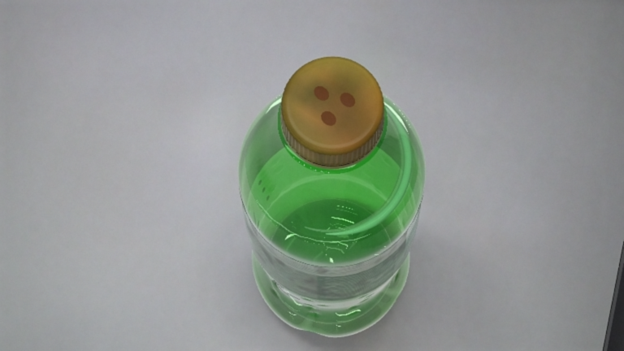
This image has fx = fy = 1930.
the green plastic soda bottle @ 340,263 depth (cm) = 62.7
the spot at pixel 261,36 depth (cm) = 81.9
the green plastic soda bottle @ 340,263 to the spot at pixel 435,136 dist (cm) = 19.1
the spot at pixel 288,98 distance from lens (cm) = 55.7
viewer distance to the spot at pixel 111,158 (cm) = 80.7
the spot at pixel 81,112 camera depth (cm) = 81.1
